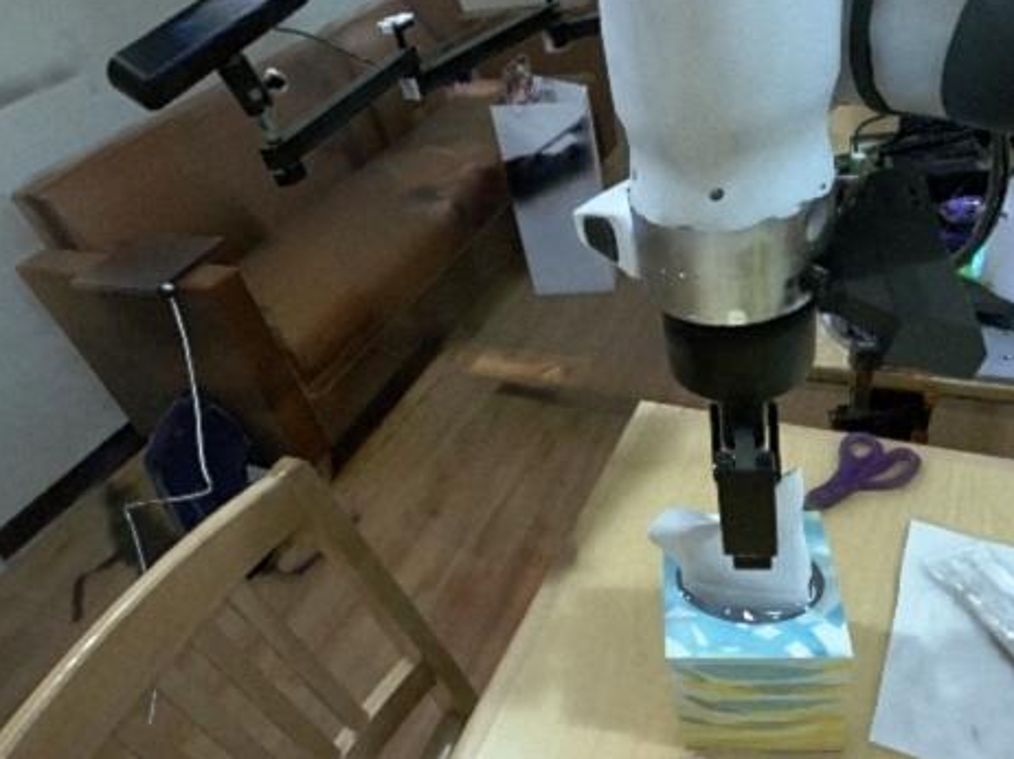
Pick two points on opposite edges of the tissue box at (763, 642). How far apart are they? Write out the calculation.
Real size ≈ 11.2 cm
Endpoints: (667, 662), (847, 626)
Size in the image = sqrt((847 - 667)^2 + (662 - 626)^2) = 184 px
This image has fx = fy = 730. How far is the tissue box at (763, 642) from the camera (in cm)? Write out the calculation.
Depth = focal length * real size / size in the image = 730 * 11.2 / 184 = 44.4 cm
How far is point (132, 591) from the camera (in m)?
0.623
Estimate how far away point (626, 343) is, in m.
2.207
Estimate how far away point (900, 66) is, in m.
0.280
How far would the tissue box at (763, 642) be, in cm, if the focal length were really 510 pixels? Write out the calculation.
Depth = focal length * real size / size in the image = 510 * 11.2 / 184 = 31.0 cm
